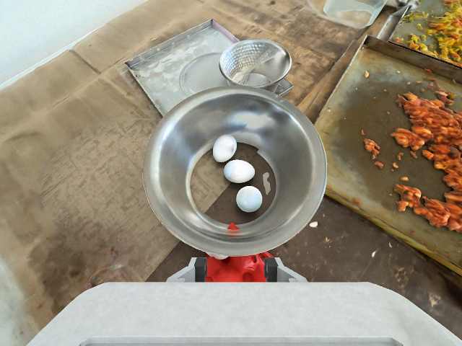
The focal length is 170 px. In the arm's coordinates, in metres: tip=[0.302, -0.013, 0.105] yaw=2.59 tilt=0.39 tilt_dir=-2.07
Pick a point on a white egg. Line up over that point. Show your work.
White egg: pixel (224, 145)
Where the gripper would land: (235, 250)
Gap right in the image ≈ -0.018 m
Gap up in the image ≈ 0.185 m
Image right, in the arm's axes = (cos(yaw), sin(yaw)) = (cos(2.59), sin(2.59)) = (-0.852, 0.524)
Image up, in the arm's axes = (-sin(yaw), cos(yaw)) = (-0.524, -0.852)
Move = gap right * image right + gap up * image up = -0.018 * (-0.852, 0.524) + 0.185 * (-0.524, -0.852) = (-0.082, -0.167) m
Target = tip + move = (0.302, -0.013) + (-0.082, -0.167) = (0.220, -0.180) m
Length of the move = sqrt((-0.082)^2 + (-0.167)^2) = 0.186 m
Lined up already (within 0.02 m)? 0.186 >= 0.02, so no
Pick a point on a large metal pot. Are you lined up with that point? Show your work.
Large metal pot: pixel (305, 151)
Where the gripper would land: (235, 250)
Gap right in the image ≈ 0.104 m
Gap up in the image ≈ 0.140 m
Image right, in the arm's axes = (cos(yaw), sin(yaw)) = (cos(2.59), sin(2.59)) = (-0.852, 0.524)
Image up, in the arm's axes = (-sin(yaw), cos(yaw)) = (-0.524, -0.852)
Move = gap right * image right + gap up * image up = 0.104 * (-0.852, 0.524) + 0.140 * (-0.524, -0.852) = (-0.162, -0.065) m
Target = tip + move = (0.302, -0.013) + (-0.162, -0.065) = (0.140, -0.078) m
Length of the move = sqrt((-0.162)^2 + (-0.065)^2) = 0.175 m
Lined up (within 0.02 m)? 0.175 >= 0.02, so no
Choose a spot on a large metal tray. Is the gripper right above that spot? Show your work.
Large metal tray: pixel (385, 163)
Where the gripper would land: (235, 250)
Gap right in the image ≈ 0.312 m
Gap up in the image ≈ 0.163 m
Image right, in the arm's axes = (cos(yaw), sin(yaw)) = (cos(2.59), sin(2.59)) = (-0.852, 0.524)
Image up, in the arm's axes = (-sin(yaw), cos(yaw)) = (-0.524, -0.852)
Move = gap right * image right + gap up * image up = 0.312 * (-0.852, 0.524) + 0.163 * (-0.524, -0.852) = (-0.351, 0.025) m
Target = tip + move = (0.302, -0.013) + (-0.351, 0.025) = (-0.049, 0.012) m
Length of the move = sqrt((-0.351)^2 + 0.025^2) = 0.352 m
Lined up (within 0.02 m)? 0.352 >= 0.02, so no
